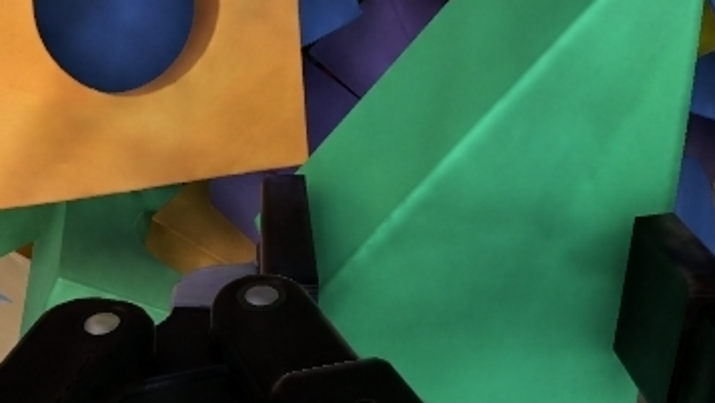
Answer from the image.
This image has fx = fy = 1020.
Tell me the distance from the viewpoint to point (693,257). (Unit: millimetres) roughly 140 mm
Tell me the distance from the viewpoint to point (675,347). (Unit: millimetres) roughly 138 mm
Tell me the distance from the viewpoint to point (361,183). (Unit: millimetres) roughly 152 mm
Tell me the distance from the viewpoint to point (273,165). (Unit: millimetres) roughly 223 mm
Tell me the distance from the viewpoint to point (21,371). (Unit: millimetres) roughly 102 mm
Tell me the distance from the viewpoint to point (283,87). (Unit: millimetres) roughly 222 mm
